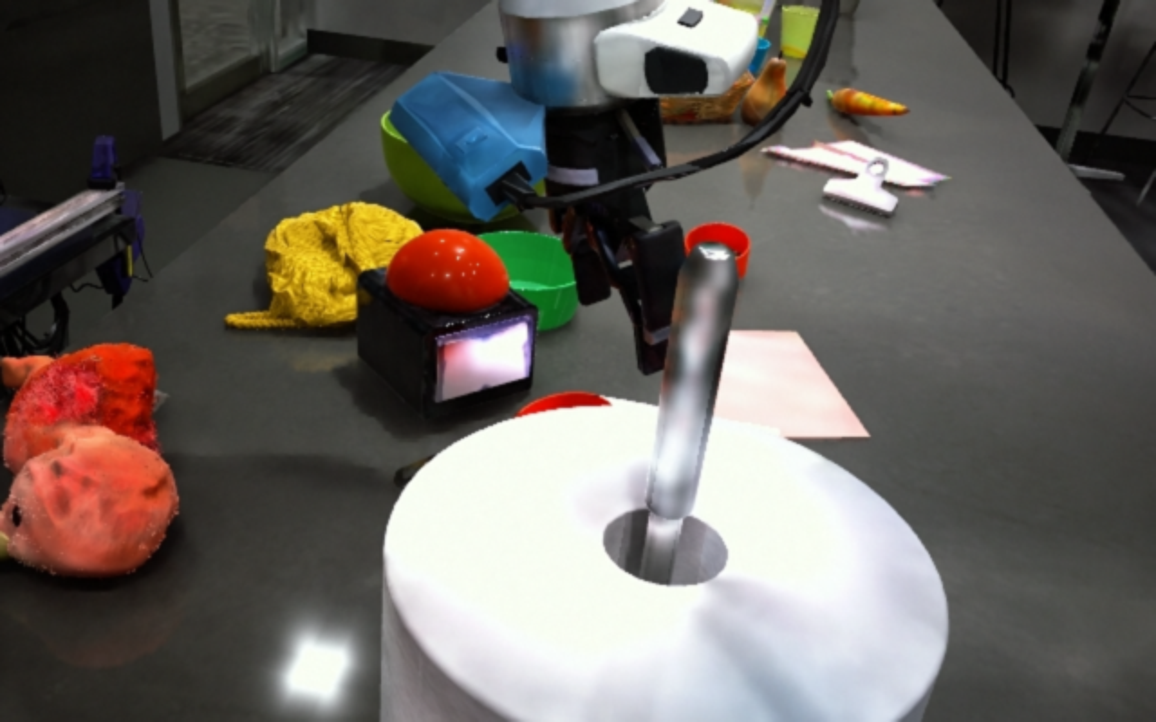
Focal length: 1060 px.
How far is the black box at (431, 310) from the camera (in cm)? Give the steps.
Actual size ≈ 12.9 cm
Edge pixels: (392, 258), (497, 398)
Size in the image = √((497 - 392)² + (398 - 258)²) = 175 px
Distance = focal length × actual size / size in the image = 1060 × 12.9 / 175 = 78.1 cm
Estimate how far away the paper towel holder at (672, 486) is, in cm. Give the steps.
Actual size ≈ 1.6 cm
Edge pixels: (657, 407), (713, 417)
Size in the image = √((713 - 657)² + (417 - 407)²) = 57 px
Distance = focal length × actual size / size in the image = 1060 × 1.6 / 57 = 29.8 cm
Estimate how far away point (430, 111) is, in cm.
56.2
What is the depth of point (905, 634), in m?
0.299
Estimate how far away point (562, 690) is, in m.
0.267
